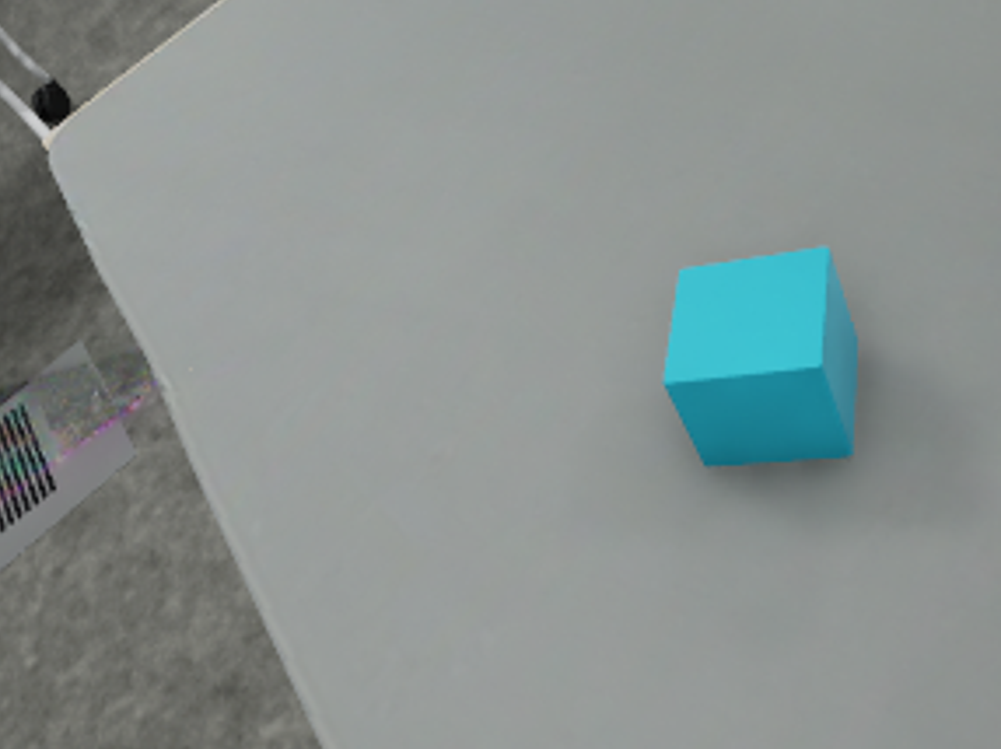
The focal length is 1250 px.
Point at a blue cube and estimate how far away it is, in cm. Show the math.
Pixel: (771, 386)
Edge pixels: (752, 259), (766, 461)
Apparent size = sqrt((766 - 752)^2 + (461 - 259)^2) = 202 px
Actual size ≈ 5.4 cm
Depth = focal length * actual size / apparent size = 1250 * 5.4 / 202 = 33.4 cm
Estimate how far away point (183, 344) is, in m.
0.503
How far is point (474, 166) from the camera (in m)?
0.479
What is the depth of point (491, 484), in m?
0.385
